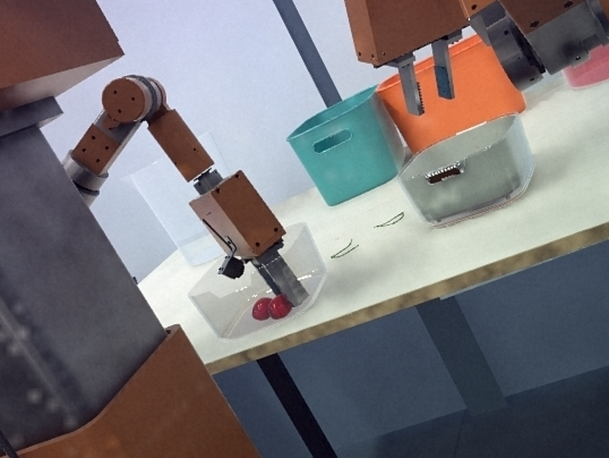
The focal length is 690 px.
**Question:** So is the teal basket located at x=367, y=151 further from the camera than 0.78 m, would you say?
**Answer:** yes

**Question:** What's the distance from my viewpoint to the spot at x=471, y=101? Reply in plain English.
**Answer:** Its depth is about 1.22 m.

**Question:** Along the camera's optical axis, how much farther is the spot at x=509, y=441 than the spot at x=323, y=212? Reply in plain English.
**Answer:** Around 0.40 m deeper.

